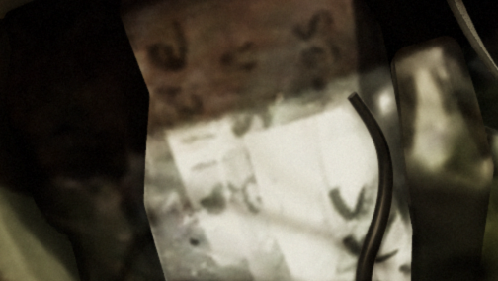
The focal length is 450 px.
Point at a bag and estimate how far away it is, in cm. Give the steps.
Location: (250, 161)
Endpoints: (145, 176), (401, 142)
Span in the image = √((401 − 145)² + (176 − 142)²) = 258 px
Real span ≈ 9.2 cm
Depth = focal length × real span ÷ span in the image = 450 × 9.2 ÷ 258 = 16.0 cm
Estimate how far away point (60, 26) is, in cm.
18.0
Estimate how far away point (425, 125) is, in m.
0.152
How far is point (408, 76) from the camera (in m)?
0.153
